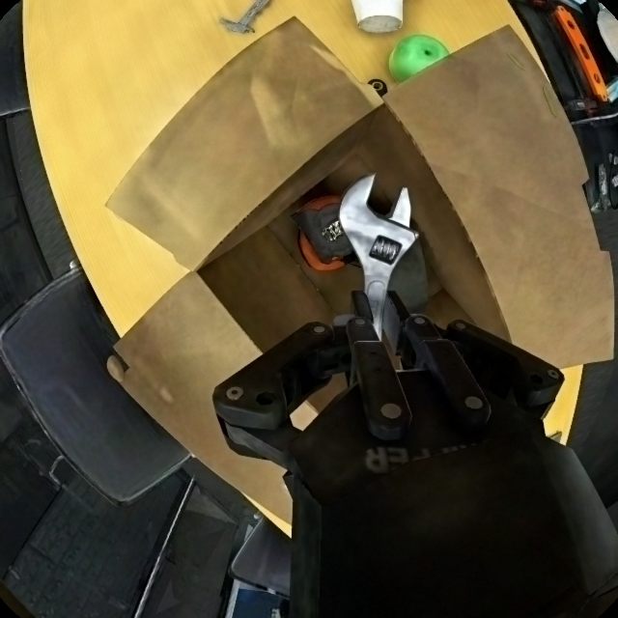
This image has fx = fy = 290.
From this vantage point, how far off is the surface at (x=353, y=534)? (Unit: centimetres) Approx. 3.7 cm
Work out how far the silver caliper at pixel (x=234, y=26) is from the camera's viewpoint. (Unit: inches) Approx. 10.9 in
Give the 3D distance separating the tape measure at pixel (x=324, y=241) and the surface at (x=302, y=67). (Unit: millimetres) Approx. 209 mm
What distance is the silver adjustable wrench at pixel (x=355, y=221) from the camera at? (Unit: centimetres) Approx. 13.7 cm
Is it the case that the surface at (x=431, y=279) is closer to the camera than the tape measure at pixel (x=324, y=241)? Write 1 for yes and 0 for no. 0
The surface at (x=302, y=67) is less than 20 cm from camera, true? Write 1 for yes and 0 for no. 1
